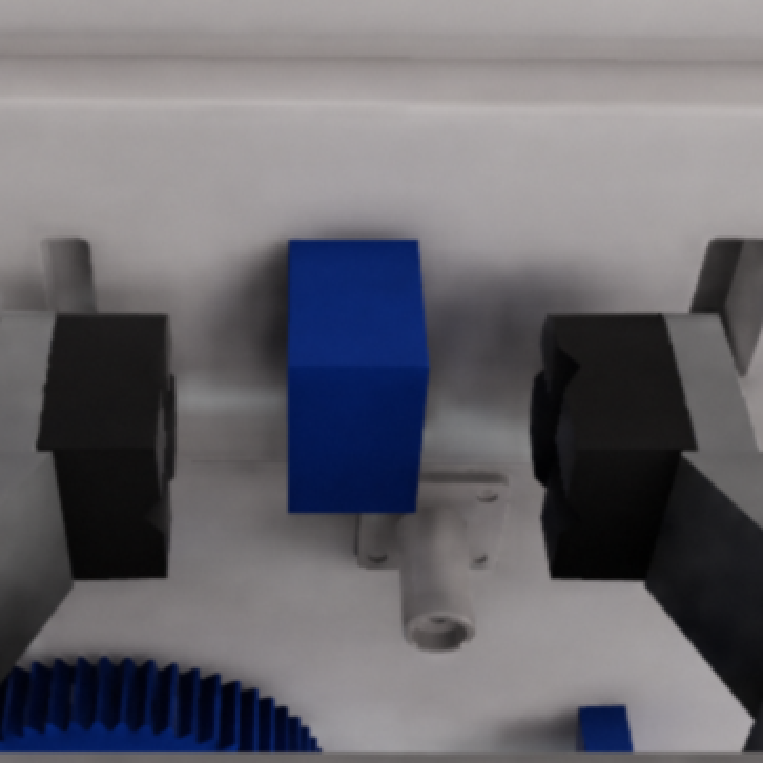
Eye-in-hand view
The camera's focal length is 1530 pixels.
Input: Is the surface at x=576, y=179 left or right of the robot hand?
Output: Right.
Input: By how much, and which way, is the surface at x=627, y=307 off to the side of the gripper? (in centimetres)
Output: Right by 2.7 centimetres.
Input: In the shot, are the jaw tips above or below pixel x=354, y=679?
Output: Above.
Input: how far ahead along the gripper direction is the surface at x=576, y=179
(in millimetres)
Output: 10 millimetres.
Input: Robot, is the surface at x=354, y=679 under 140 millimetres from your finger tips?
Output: Yes.
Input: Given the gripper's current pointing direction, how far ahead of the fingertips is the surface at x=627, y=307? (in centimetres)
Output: 1.0 centimetres.
